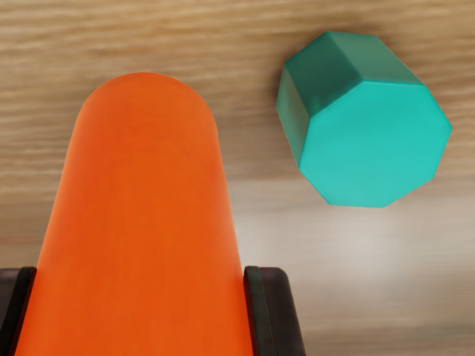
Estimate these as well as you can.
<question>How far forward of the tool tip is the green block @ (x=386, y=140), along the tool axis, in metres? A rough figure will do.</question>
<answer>0.06m.</answer>
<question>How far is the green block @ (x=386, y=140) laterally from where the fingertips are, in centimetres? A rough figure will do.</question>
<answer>Right 6cm.</answer>
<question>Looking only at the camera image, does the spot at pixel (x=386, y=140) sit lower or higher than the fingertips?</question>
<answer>Higher.</answer>
